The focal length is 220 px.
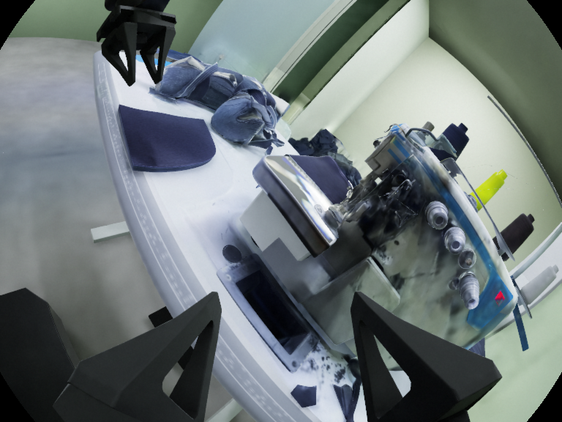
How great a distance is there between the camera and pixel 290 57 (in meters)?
1.286

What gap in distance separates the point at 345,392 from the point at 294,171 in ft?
0.934

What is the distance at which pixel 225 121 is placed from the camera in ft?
1.365

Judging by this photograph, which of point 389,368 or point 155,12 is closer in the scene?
point 155,12

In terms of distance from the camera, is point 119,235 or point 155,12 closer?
point 155,12

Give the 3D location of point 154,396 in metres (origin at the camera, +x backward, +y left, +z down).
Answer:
(-0.040, 0.035, 0.052)

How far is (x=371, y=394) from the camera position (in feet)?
0.217

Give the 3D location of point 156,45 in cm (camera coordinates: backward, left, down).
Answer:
(-21.3, 17.2, -22.9)

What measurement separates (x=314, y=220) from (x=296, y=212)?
0.018m

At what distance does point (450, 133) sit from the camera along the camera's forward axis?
0.351 meters

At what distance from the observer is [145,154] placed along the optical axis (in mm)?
252

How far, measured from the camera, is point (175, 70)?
35.9cm

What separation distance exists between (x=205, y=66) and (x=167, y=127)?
20.5cm

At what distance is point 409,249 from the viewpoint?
20.3cm

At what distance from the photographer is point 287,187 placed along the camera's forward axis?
0.690ft

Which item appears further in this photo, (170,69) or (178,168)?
(170,69)

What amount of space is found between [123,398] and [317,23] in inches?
67.12

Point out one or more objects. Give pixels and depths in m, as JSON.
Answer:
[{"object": "dark thread cone", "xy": [512, 240], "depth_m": 0.299}, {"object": "dark fabric scrap", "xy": [304, 393], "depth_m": 0.184}, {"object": "dark navy fabric panel", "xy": [158, 141], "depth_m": 0.283}]
